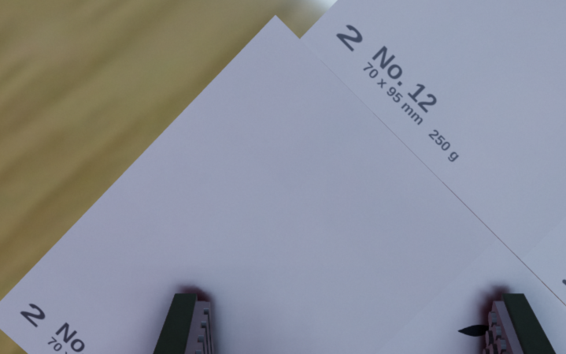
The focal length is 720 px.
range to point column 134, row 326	0.167 m
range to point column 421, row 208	0.160 m
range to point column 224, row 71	0.156 m
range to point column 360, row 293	0.164 m
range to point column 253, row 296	0.165 m
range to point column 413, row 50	0.154 m
